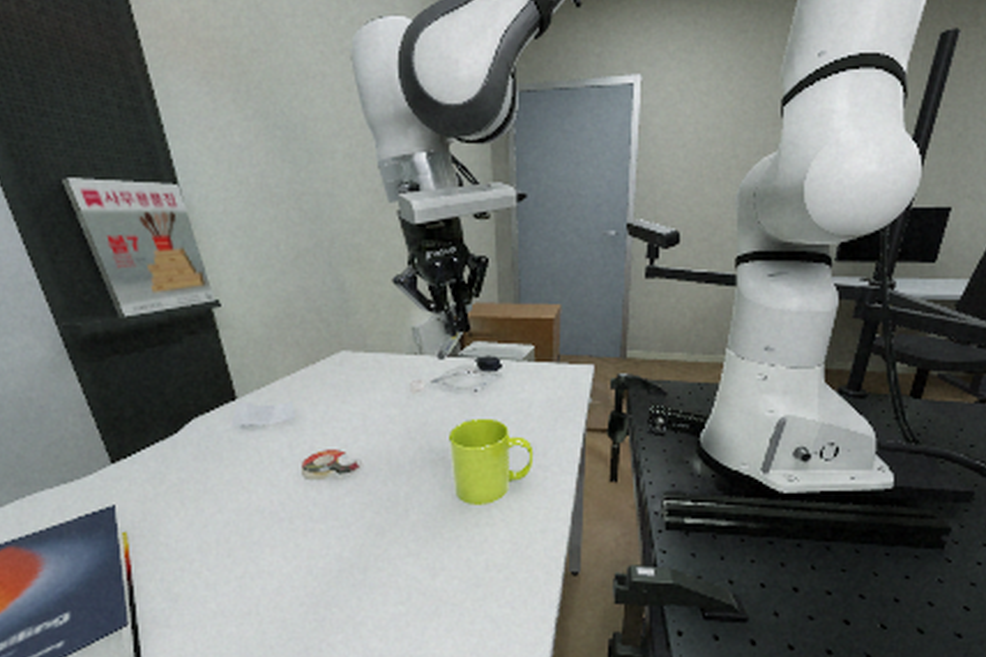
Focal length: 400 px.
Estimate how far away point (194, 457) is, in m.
0.678
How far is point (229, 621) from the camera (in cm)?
40.2
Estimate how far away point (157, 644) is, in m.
0.379
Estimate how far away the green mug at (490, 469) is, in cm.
58.5
